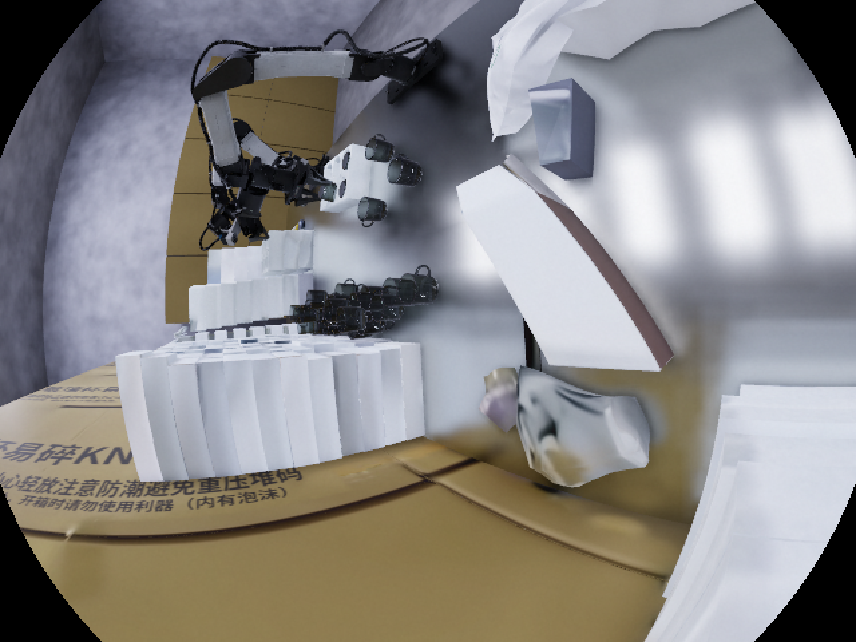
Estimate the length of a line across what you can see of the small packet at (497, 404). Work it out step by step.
Physical size: about 8.0 cm
Endpoints: (497, 425), (499, 367)
Size in the image = sqrt((499 - 497)^2 + (425 - 367)^2) = 58 px
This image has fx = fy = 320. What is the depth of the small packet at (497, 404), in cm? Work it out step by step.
Distance from the camera = focal length * physical size / size in the image = 320 * 8.0 / 58 = 44.1 cm
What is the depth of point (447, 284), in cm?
50.9
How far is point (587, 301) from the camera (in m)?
0.240
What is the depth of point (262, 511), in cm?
29.2
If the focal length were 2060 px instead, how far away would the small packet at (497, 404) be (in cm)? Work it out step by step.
Distance from the camera = focal length * physical size / size in the image = 2060 * 8.0 / 58 = 284.1 cm
